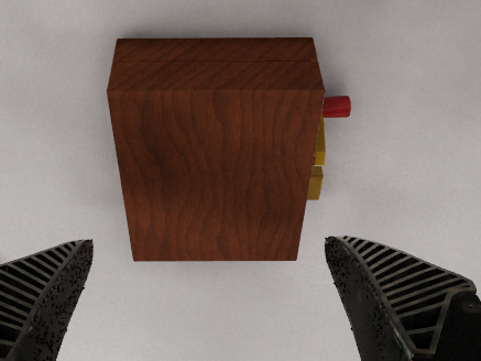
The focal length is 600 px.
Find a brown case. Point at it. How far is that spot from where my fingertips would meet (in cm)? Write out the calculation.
Where the fingertips would meet: pixel (208, 216), depth ≈ 21.1 cm
Brown case: pixel (190, 156), depth ≈ 18.6 cm
Forward = object depth - fingertip depth = 18.6 - 21.1 = -2.5 cm
Right of the fingertips ≈ -0.6 cm
Down from the fingertips ≈ -2.0 cm
Straight-line distance = √(forward² + right² + down²) = √((-2.5)² + (-0.6)² + (-2.0)²) = 3.3 cm
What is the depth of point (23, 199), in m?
0.242
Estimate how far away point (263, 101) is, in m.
0.171
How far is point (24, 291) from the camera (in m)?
0.160
